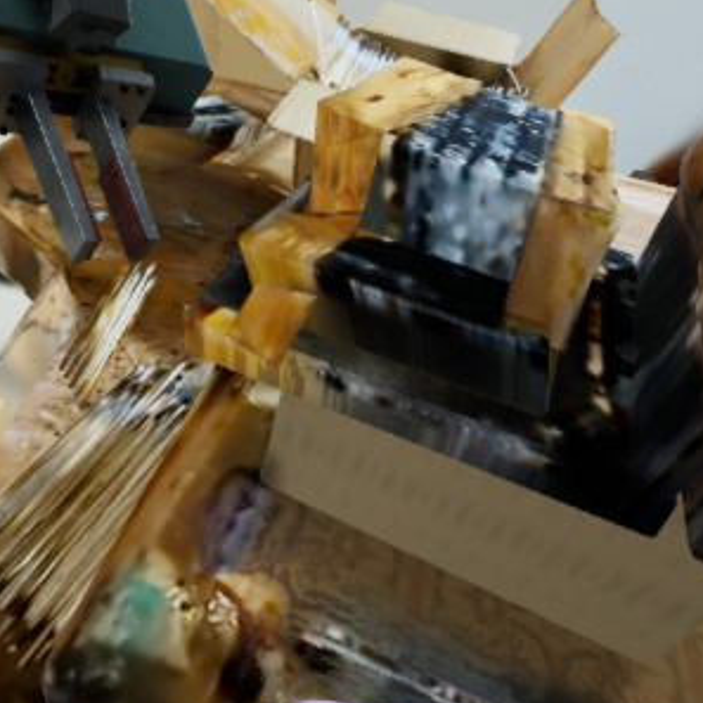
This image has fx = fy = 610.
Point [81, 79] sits 26.5cm from the camera.
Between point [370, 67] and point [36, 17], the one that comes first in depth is point [36, 17].
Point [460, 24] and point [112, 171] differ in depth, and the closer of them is point [112, 171].
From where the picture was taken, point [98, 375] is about 43.6cm away.
